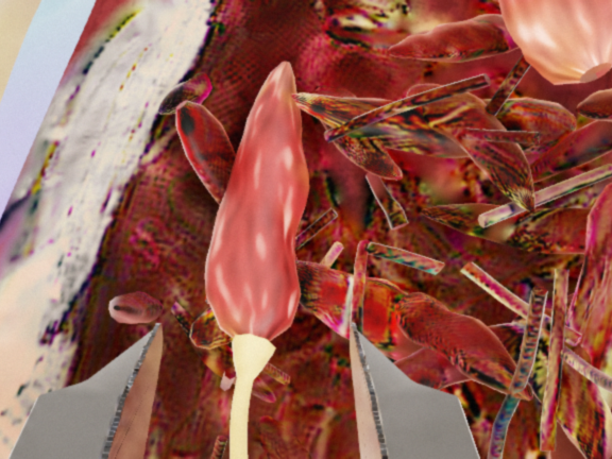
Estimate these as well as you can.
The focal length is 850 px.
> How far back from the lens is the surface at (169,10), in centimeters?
27.2
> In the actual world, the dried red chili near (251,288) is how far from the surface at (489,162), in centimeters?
6.9
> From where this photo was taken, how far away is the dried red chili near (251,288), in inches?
7.9
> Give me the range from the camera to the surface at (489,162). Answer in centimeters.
21.7
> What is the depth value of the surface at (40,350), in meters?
0.250
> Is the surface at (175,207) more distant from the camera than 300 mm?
No
